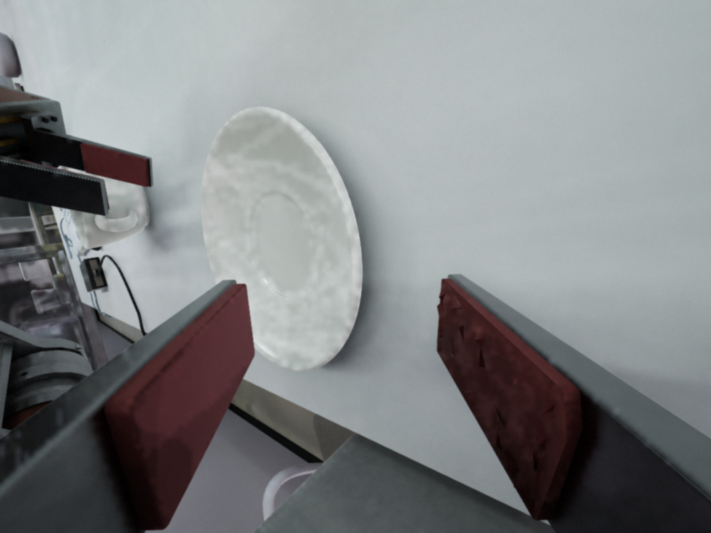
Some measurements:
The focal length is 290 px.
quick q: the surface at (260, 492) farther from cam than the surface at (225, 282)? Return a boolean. true
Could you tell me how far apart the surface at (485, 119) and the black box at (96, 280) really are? approximately 900 mm
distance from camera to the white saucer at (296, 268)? approximately 170 mm
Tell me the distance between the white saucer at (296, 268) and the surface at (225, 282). approximately 99 mm
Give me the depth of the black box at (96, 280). approximately 676 mm
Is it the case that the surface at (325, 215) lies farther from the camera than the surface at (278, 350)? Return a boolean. false
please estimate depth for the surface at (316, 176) approximately 130 mm
